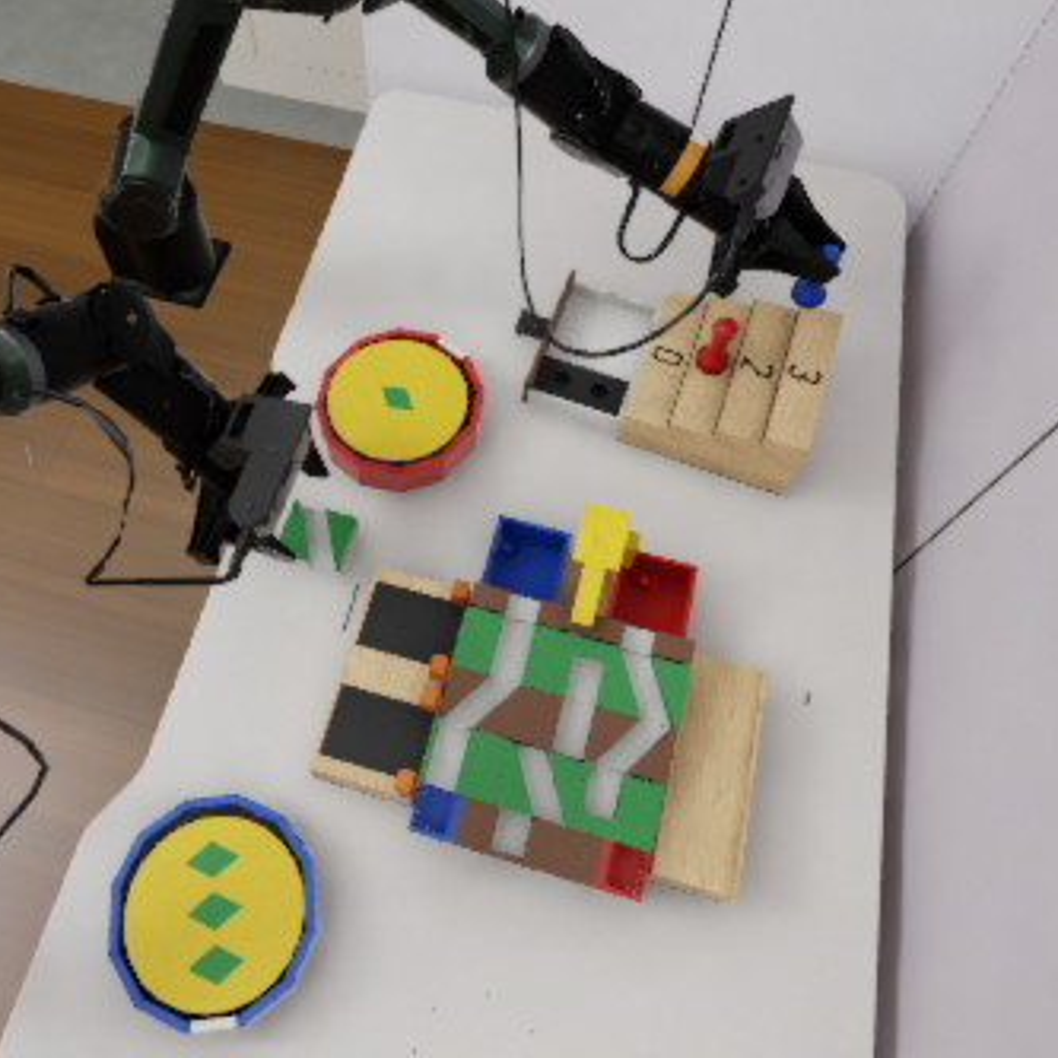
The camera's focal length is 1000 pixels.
Looking at this photo, what's the depth of the blue round container at 278,989?
Answer:
680 mm
How far is the maze from where the picture was taken?
Answer:
786 mm
Check whether the yellow disc at 389,379 measures more than 90 mm from side to side.
Answer:
Yes
How much is the width of the red round container at 436,462?
Answer:
152 mm
